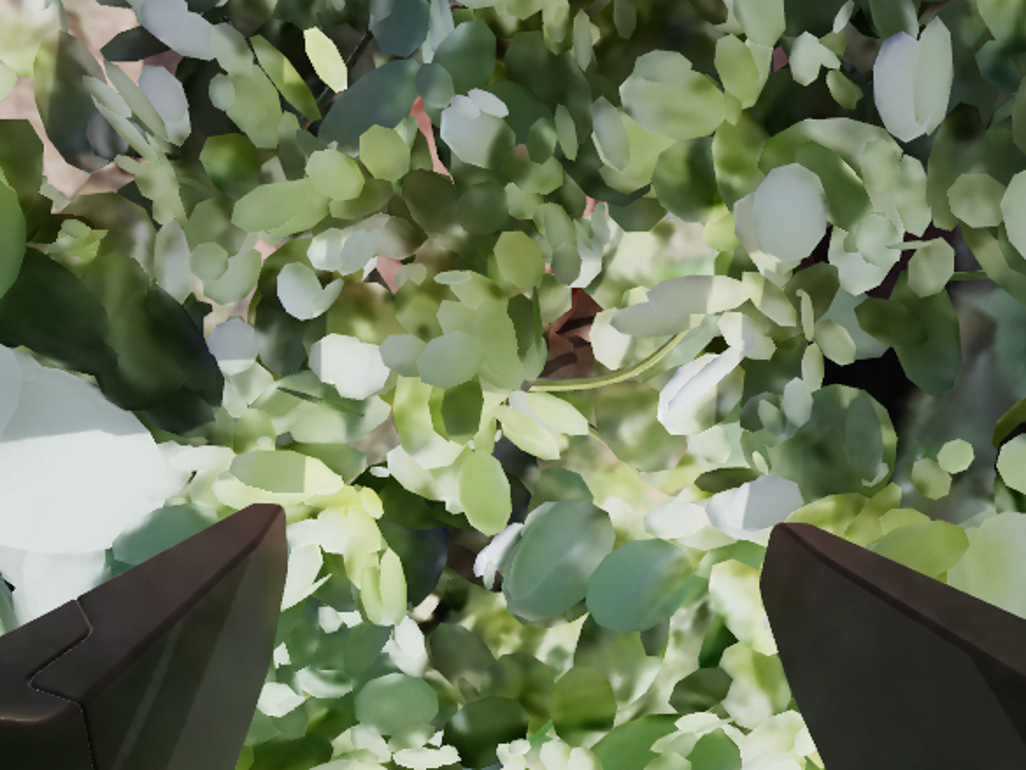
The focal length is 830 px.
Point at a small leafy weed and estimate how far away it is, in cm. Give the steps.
Location: (449, 462)
Edge pixels: (470, 581), (831, 265)
Size in pixels = √((831 - 470)² + (581 - 265)²) = 480 px
True size ≈ 7.7 cm
Distance = focal length × true size / size in pixels = 830 × 7.7 / 480 = 13.3 cm
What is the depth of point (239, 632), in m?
0.09
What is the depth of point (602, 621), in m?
0.14
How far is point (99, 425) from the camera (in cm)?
12.8
